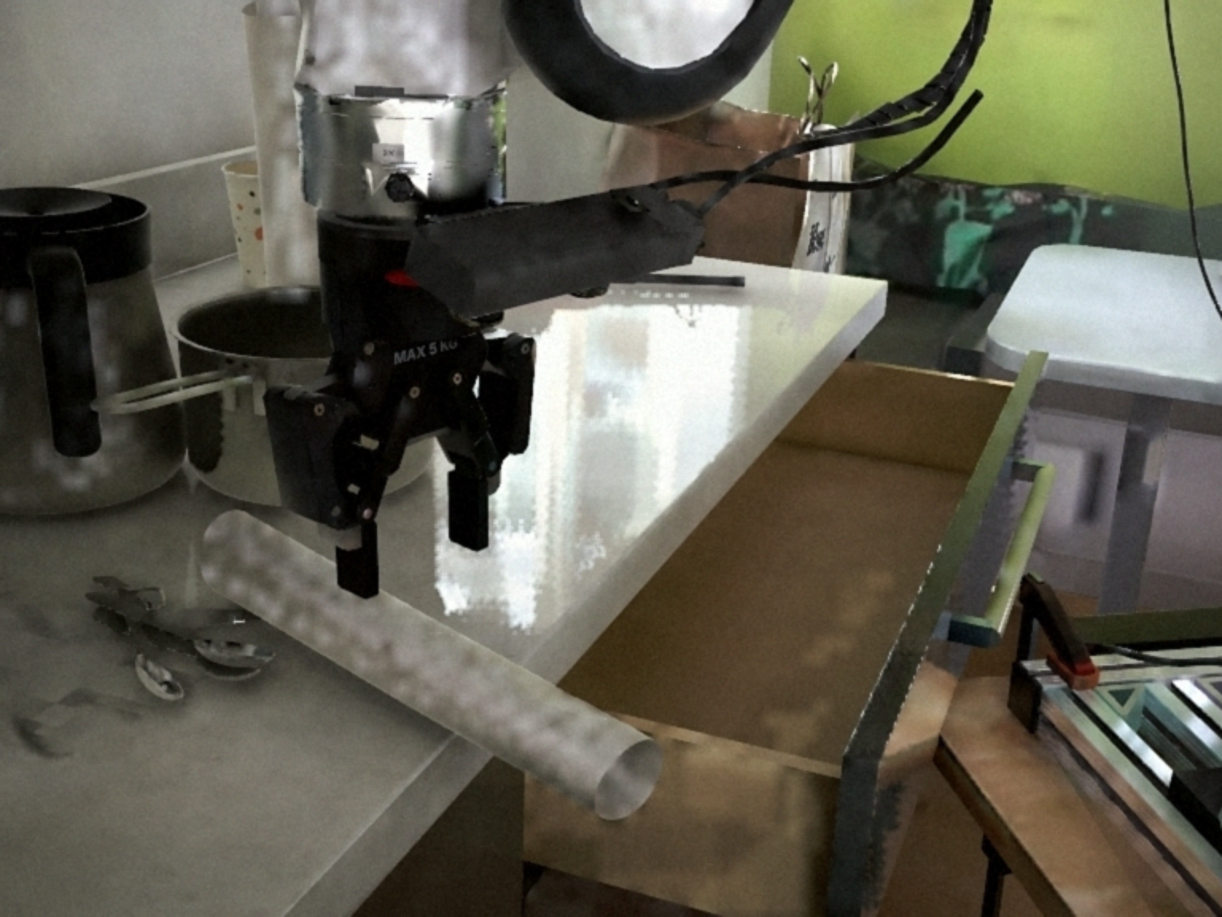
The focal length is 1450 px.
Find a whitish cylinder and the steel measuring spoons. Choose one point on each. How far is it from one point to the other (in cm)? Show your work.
Whitish cylinder: at (382, 629), depth ≈ 68.7 cm
Steel measuring spoons: at (167, 626), depth ≈ 74.1 cm
Offset in the image plane ≈ 11.9 cm
Depth offset = 74.1 - 68.7 = 5.4 cm
Straight-line distance = √(offset in the image plane² + depth offset²) = √(11.9² + 5.4²) = 13.1 cm
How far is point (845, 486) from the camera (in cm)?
144.1
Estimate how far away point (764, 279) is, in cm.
151.2
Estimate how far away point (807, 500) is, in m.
1.403
